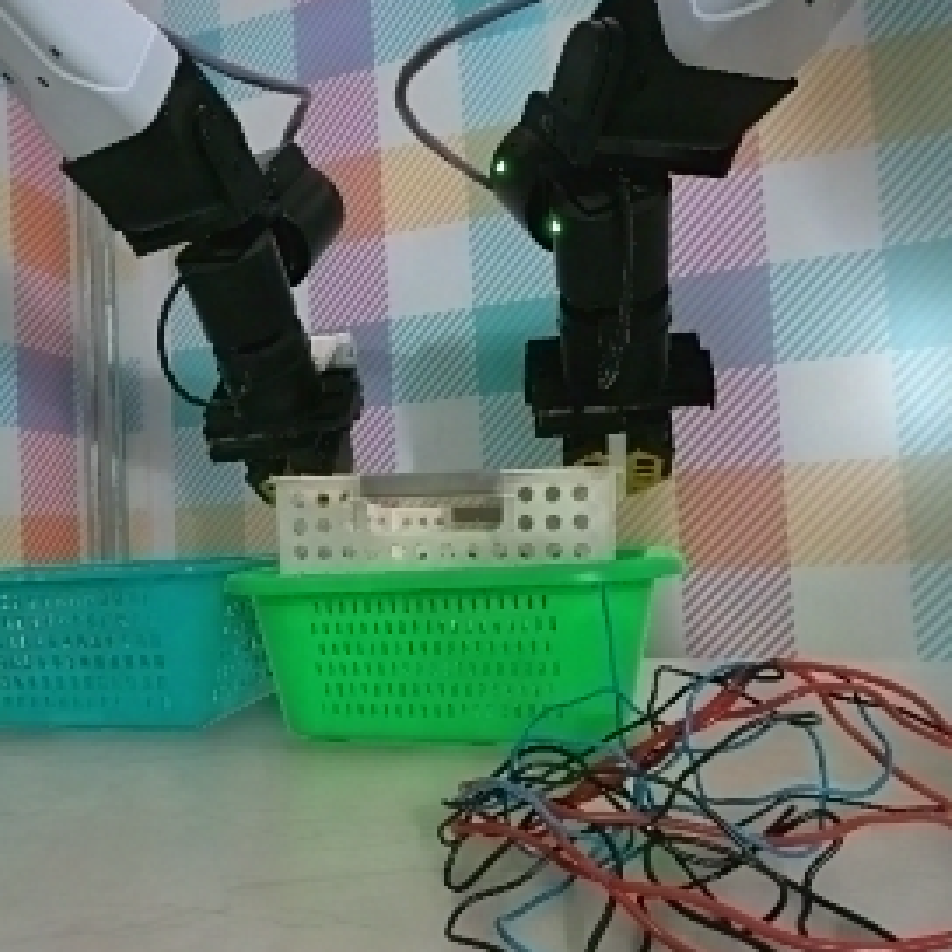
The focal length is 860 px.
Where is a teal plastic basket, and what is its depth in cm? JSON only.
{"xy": [180, 600], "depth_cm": 52.0}
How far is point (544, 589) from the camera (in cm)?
43.7
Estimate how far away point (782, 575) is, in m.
0.73
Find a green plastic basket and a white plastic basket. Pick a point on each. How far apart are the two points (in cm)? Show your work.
Green plastic basket: at (376, 694), depth ≈ 47.6 cm
White plastic basket: at (600, 512), depth ≈ 46.4 cm
Gap in the image plane ≈ 15.8 cm
Depth gap = 47.6 - 46.4 = 1.2 cm
Straight-line distance = √(gap in the image plane² + depth gap²) = √(15.8² + 1.2²) = 15.8 cm
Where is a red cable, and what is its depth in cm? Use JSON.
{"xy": [932, 939], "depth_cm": 20.2}
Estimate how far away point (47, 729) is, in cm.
57.4
